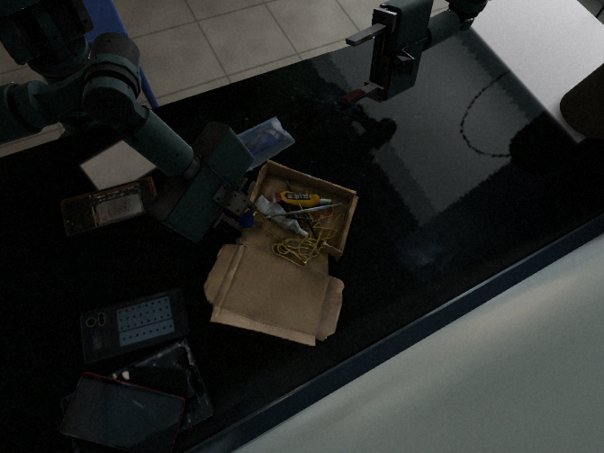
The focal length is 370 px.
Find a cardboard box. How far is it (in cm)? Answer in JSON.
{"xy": [274, 310], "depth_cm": 57.9}
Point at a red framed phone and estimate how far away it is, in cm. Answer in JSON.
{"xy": [159, 419], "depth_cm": 51.9}
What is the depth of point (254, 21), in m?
2.01
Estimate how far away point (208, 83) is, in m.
1.81
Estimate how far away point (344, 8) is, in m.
2.11
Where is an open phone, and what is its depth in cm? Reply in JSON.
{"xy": [78, 211], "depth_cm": 64.2}
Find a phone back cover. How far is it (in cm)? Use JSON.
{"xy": [121, 330], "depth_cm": 57.6}
